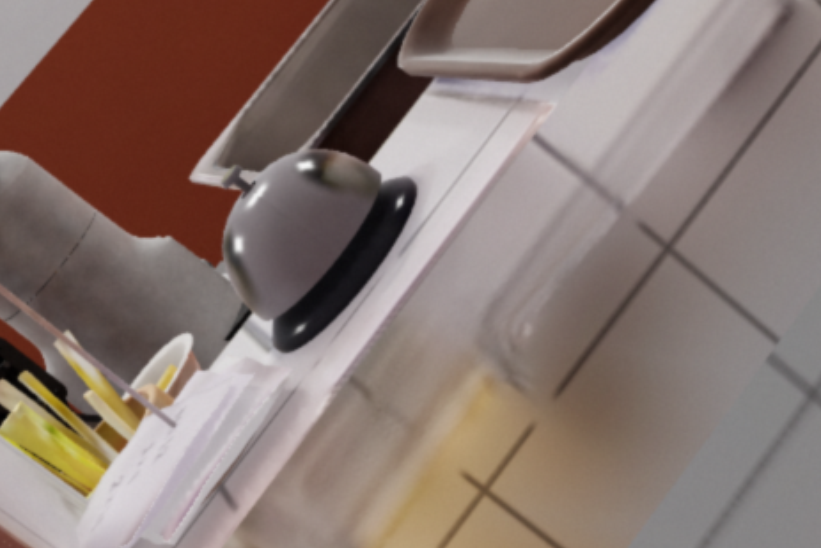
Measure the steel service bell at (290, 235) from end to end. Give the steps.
Real span ~ 7.7 cm
Opposite edges: (237, 293), (360, 159)
Span in pixels = sqrt((360 - 237)**2 + (293 - 159)**2) = 182 px
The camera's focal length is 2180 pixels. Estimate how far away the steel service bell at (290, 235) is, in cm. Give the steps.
Depth = focal length * real span / span in pixels = 2180 * 7.7 / 182 = 92.2 cm
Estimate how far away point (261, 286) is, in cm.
92.0
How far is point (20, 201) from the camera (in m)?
1.66
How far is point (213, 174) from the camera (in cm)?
144.2
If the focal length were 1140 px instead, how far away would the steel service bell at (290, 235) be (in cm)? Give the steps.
Depth = focal length * real span / span in pixels = 1140 * 7.7 / 182 = 48.2 cm
